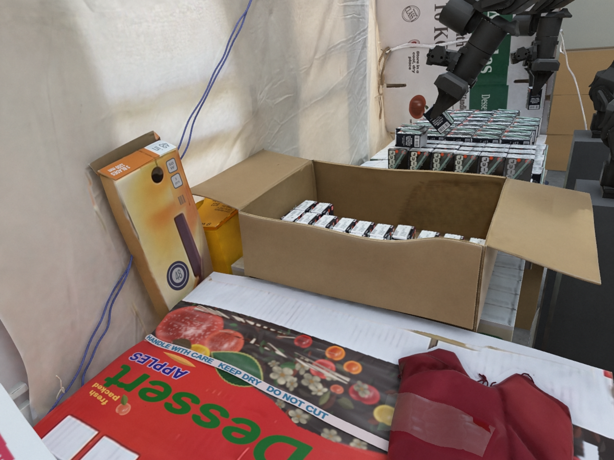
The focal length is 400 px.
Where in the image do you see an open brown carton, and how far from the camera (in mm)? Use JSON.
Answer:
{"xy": [450, 275], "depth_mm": 519}

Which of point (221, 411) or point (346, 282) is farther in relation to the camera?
point (346, 282)

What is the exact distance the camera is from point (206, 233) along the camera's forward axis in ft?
2.477

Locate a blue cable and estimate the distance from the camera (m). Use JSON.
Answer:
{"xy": [117, 293], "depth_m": 0.619}

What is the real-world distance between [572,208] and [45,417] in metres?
0.779

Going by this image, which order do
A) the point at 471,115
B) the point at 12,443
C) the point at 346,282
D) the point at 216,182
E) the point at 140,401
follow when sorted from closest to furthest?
the point at 12,443 → the point at 140,401 → the point at 346,282 → the point at 216,182 → the point at 471,115

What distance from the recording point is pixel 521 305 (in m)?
1.724

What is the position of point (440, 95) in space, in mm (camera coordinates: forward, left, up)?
(827, -277, 281)

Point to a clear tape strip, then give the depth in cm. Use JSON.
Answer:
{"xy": [410, 417], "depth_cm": 42.0}

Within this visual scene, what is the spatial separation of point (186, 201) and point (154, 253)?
109 millimetres

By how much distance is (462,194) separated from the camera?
0.743 meters

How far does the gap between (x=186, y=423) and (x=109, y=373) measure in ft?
0.538

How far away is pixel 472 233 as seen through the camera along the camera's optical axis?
763 mm

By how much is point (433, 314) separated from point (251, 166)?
475 mm

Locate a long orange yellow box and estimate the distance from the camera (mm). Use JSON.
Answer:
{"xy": [162, 235], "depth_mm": 651}

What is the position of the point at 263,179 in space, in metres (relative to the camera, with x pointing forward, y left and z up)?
(0.775, 0.085, 0.099)

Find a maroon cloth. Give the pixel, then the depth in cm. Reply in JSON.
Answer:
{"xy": [522, 408], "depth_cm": 42.5}

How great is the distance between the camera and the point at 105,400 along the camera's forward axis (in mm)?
515

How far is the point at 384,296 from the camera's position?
0.575 m

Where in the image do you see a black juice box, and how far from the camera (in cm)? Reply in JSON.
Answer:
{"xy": [439, 120], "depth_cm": 86.7}

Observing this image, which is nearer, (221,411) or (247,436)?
(247,436)

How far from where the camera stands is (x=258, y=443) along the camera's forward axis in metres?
0.442

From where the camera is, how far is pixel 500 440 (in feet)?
1.258
